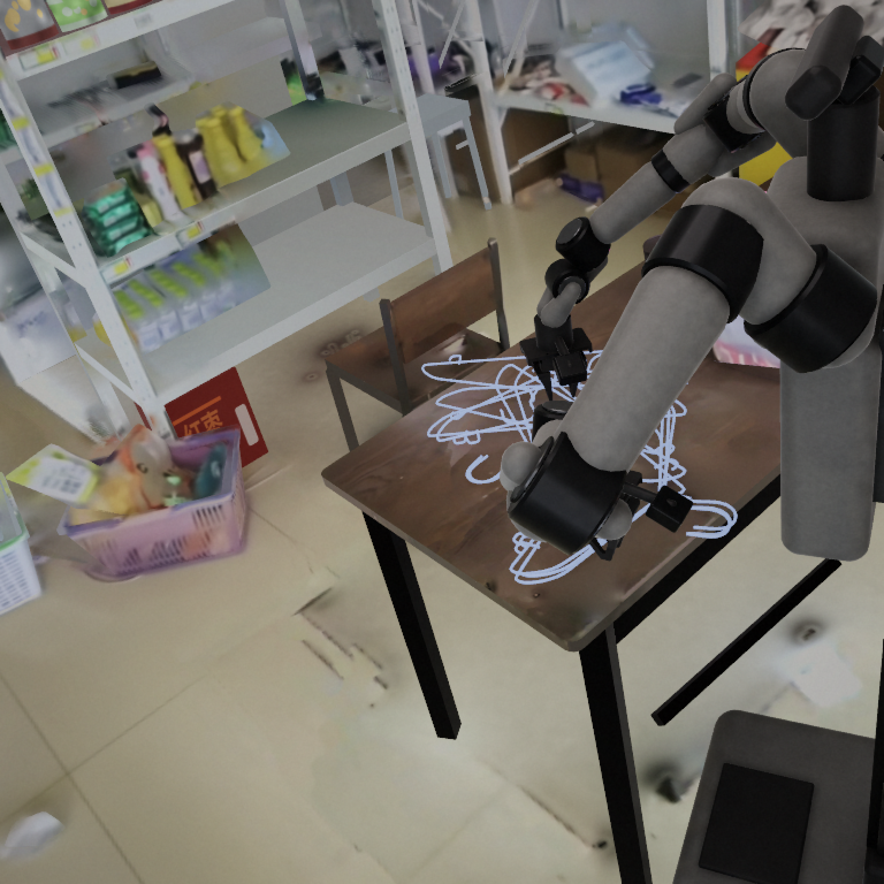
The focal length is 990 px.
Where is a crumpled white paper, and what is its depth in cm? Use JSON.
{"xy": [48, 825], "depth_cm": 208.7}
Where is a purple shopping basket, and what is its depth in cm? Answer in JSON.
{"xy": [205, 515], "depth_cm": 264.8}
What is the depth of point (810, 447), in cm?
101.9
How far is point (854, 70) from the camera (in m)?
0.835
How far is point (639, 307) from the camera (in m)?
0.790
